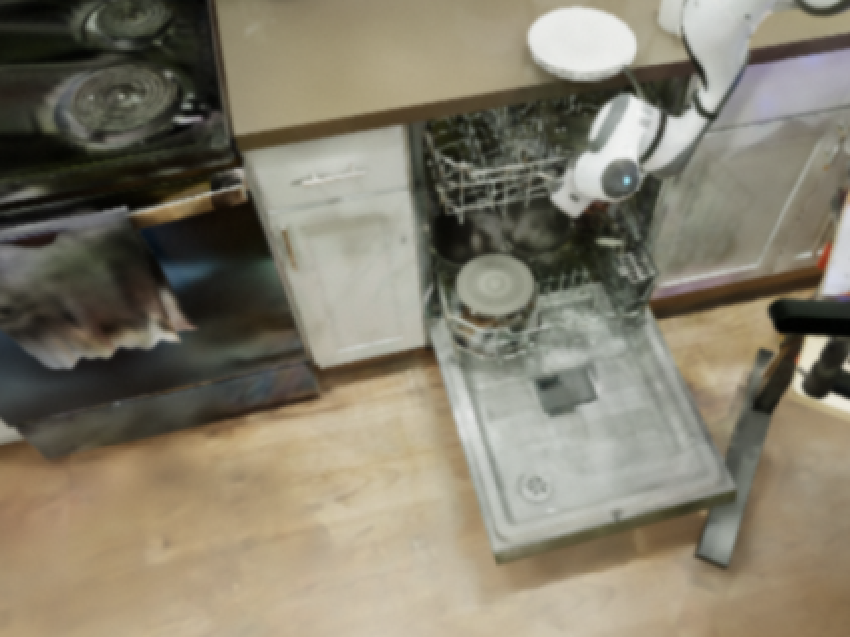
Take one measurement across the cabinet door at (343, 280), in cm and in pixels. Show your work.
Actual span ≈ 29.2 cm
Edge pixels: (294, 290), (416, 267)
Apparent span = sqrt((416 - 294)^2 + (290 - 267)^2) = 124 px
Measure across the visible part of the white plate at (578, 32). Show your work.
Actual span ≈ 19.9 cm
Edge pixels: (528, 40), (633, 40)
Apparent span = 633 - 528 = 105 px
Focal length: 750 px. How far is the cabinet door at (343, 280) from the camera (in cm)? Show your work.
Depth = focal length * actual span / apparent span = 750 * 29.2 / 124 = 176.6 cm
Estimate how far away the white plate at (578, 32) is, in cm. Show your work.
Depth = focal length * actual span / apparent span = 750 * 19.9 / 105 = 142.1 cm
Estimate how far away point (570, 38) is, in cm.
144.6
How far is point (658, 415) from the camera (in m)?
1.90
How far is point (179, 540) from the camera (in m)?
1.94
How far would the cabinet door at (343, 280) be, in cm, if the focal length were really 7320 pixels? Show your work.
Depth = focal length * actual span / apparent span = 7320 * 29.2 / 124 = 1723.7 cm
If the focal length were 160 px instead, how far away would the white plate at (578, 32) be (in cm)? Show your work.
Depth = focal length * actual span / apparent span = 160 * 19.9 / 105 = 30.3 cm
